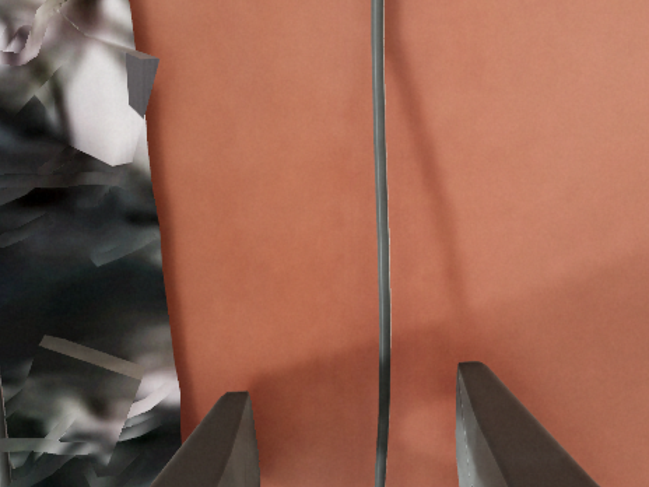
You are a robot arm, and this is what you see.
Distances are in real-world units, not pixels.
(1) distance from point [143, 195] to point [111, 2]?
Solution: 2.1 centimeters.
(2) Point [37, 24] — depth?
Solution: 9.2 centimeters.
(3) I want to know how far point [23, 48] is from the camera.
Solution: 9.5 centimeters.
(4) Less than 22 centimeters between the lens and point [111, 435]? (yes/no)
Solution: Yes.
(5) Using depth, how far is point [23, 48] from point [523, 435]?
Solution: 6.2 centimeters.
